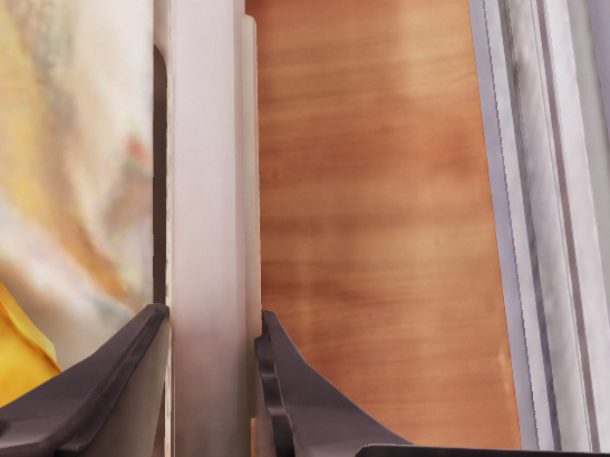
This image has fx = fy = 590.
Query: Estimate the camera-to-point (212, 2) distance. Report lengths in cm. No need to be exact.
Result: About 13 centimeters.
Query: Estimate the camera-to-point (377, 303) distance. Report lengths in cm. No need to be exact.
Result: About 23 centimeters.
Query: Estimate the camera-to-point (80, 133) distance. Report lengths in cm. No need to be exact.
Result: About 14 centimeters.
